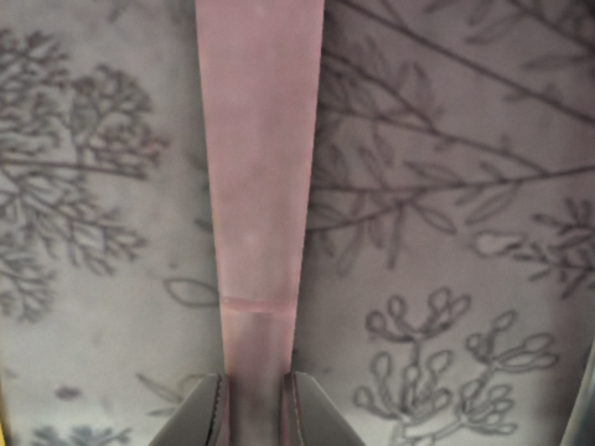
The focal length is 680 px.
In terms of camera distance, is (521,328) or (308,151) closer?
(308,151)

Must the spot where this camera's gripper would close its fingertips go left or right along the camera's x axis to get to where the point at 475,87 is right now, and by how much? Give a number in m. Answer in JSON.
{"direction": "right", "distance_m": 0.031}

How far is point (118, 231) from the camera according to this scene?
103 millimetres

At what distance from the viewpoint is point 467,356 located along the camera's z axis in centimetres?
11.2

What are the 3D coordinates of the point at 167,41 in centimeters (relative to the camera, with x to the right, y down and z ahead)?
(-1.8, -2.6, 9.5)

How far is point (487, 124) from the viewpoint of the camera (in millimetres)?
101

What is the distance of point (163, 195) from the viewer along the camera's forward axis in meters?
0.102

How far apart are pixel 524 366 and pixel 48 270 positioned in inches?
3.06

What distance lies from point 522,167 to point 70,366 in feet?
0.254

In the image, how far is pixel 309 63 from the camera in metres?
0.086

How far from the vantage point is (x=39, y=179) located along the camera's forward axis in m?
0.100

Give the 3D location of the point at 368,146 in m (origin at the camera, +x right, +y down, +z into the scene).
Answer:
(0.010, -0.011, 0.101)

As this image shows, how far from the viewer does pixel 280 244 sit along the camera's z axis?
0.092m

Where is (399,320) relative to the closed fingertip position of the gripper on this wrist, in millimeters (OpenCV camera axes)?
(22, -14, 9)

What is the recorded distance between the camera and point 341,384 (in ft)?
0.370

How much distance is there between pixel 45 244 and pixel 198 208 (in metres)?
0.025

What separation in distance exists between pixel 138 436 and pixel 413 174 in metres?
0.063

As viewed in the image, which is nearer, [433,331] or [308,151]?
[308,151]

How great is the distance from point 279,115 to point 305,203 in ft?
0.040

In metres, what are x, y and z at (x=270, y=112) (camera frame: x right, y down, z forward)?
(-0.003, -0.014, 0.088)

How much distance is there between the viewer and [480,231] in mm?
106

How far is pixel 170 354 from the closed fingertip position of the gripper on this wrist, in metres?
0.019

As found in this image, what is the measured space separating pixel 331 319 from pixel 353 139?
29 mm
